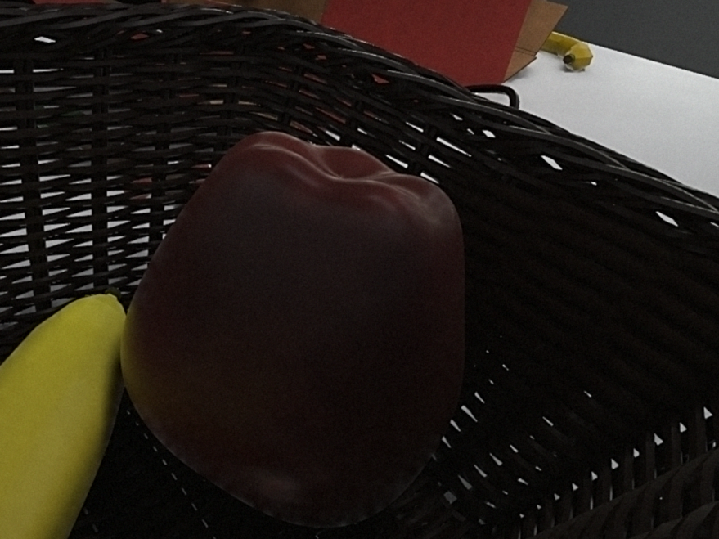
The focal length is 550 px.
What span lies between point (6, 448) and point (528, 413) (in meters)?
0.113

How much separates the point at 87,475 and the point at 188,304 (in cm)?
4.4

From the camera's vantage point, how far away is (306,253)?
0.095 m

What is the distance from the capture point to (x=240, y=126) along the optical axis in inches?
7.29

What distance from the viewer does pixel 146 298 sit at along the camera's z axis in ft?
0.364

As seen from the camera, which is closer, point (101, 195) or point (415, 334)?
point (415, 334)

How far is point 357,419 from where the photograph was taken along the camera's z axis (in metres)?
0.101

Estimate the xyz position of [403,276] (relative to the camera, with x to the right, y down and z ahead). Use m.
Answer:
(0.007, 0.001, 0.096)

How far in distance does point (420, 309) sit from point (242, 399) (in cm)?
3.6

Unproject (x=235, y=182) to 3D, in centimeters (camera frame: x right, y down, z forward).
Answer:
(-2.3, -1.6, 9.9)

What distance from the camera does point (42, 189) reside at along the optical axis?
0.154m

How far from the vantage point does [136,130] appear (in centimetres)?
16.8

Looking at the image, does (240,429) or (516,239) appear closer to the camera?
(240,429)

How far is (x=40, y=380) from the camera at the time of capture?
0.112 m

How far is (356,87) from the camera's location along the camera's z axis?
0.174m

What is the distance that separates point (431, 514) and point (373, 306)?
0.079 meters

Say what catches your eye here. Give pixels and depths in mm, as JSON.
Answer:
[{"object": "black basket", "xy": [653, 346], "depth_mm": 124}, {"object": "toy banana", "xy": [572, 57], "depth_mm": 690}, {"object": "dark red apple", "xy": [287, 304], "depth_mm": 96}]
